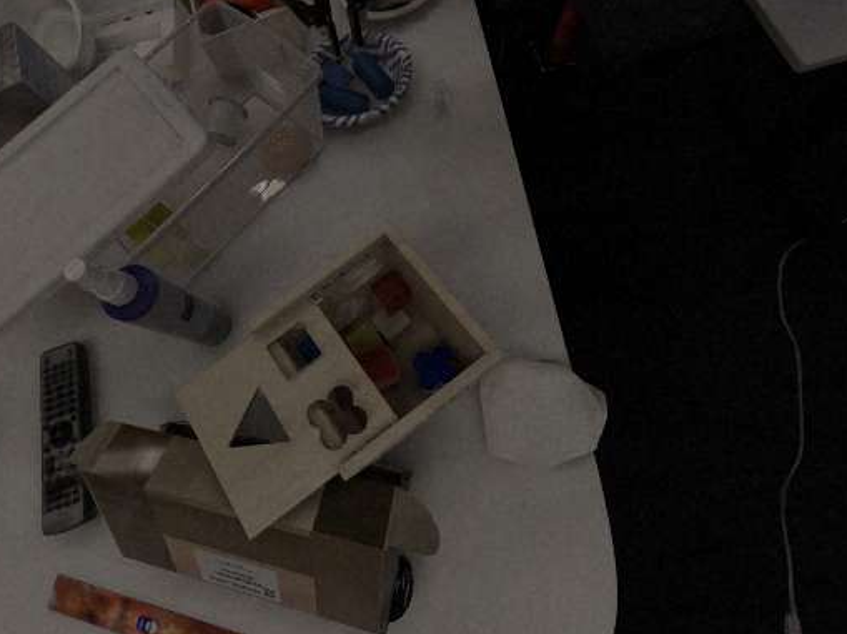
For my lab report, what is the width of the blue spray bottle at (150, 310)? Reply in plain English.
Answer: To grasp the blue spray bottle at (150, 310), the gripper must open about 50 mm.
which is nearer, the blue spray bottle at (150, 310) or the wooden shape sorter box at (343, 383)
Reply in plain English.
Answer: Checking the blue spray bottle at (150, 310) against the wooden shape sorter box at (343, 383), the one with less depth is the wooden shape sorter box.
